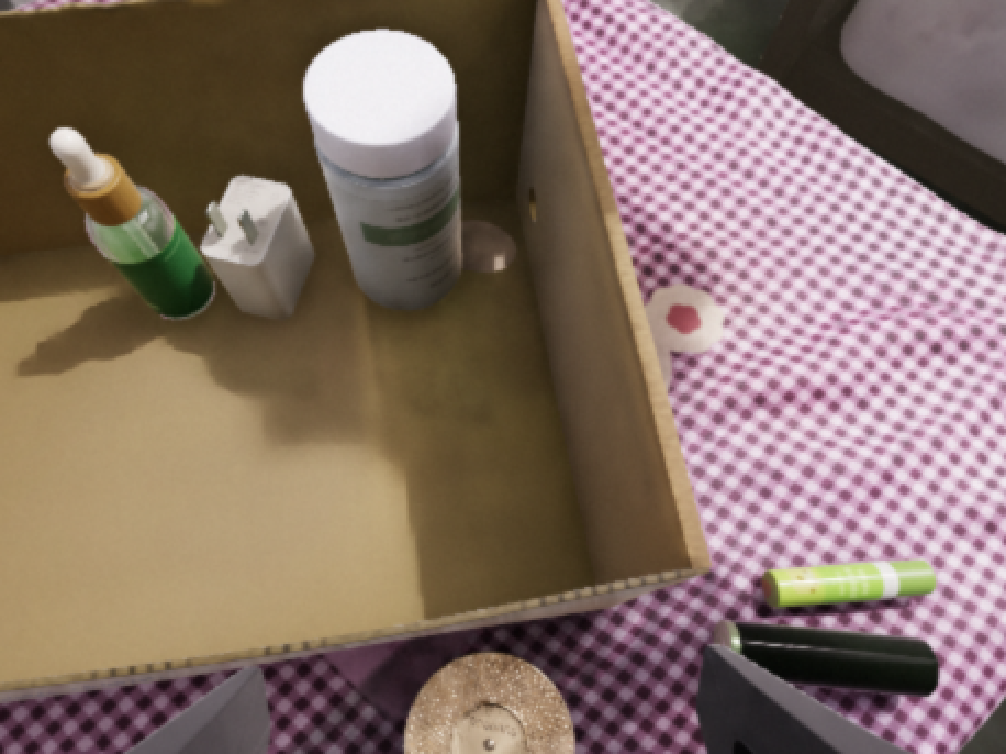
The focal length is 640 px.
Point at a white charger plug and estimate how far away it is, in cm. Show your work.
Pixel: (260, 247)
Edge pixels: (244, 311), (270, 180)
Size in pixels = √((270 − 244)² + (311 − 180)²) = 134 px
Physical size ≈ 5.7 cm
Distance from the camera = focal length × physical size / size in pixels = 640 × 5.7 / 134 = 27.2 cm
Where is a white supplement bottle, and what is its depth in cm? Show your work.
Pixel: (422, 209)
Edge pixels: (340, 227), (461, 214)
Size in pixels = √((461 − 340)² + (227 − 214)²) = 122 px
Physical size ≈ 4.8 cm
Distance from the camera = focal length × physical size / size in pixels = 640 × 4.8 / 122 = 25.2 cm
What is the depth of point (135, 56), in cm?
22.5
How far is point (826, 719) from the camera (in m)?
0.077
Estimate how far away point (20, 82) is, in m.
0.227
